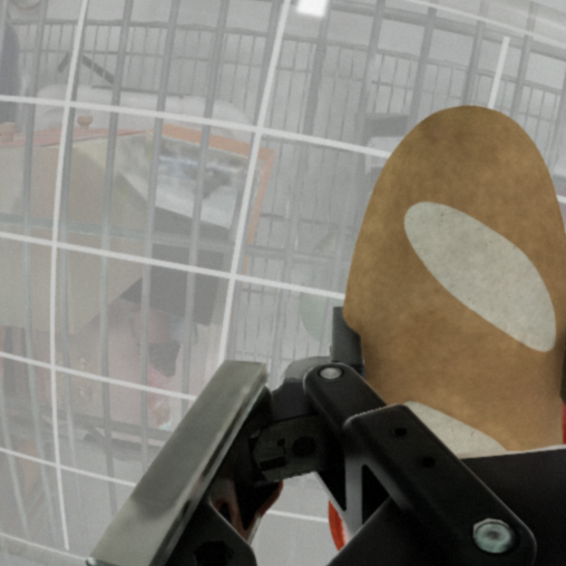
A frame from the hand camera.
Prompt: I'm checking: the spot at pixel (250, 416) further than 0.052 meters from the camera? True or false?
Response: True

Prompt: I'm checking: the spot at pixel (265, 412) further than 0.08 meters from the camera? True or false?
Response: True

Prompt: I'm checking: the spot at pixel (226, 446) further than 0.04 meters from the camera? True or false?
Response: True

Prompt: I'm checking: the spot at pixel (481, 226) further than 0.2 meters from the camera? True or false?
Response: False

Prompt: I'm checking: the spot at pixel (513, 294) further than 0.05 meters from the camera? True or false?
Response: True

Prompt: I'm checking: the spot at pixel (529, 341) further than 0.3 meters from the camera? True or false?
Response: False

